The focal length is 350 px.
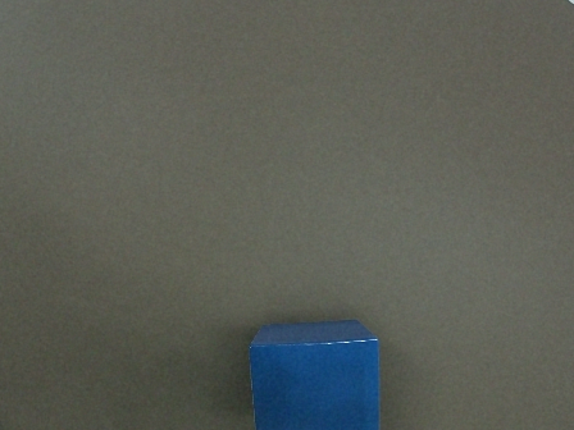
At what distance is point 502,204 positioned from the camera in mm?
177

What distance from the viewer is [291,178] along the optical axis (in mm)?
182

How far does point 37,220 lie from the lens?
18.4 centimetres

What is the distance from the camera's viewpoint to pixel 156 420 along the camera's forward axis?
0.165m

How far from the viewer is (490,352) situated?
16.5cm

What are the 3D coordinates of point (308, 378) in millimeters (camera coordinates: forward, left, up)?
(121, -8, -60)

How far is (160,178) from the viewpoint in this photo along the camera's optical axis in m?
0.185

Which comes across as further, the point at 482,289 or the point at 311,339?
the point at 482,289

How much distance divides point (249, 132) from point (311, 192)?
4.7 centimetres

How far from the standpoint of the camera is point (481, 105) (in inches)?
7.32

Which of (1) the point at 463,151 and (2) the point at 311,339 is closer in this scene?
(2) the point at 311,339

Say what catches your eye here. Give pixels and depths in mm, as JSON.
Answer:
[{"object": "blue block", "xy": [300, 370], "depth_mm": 121}]

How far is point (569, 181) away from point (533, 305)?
8.6 centimetres

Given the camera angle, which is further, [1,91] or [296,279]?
[1,91]

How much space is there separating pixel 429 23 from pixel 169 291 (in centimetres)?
22.7

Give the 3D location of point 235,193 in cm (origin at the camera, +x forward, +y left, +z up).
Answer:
(18.2, 2.7, 1.1)

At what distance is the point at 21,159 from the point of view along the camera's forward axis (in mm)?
191

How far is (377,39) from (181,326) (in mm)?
201
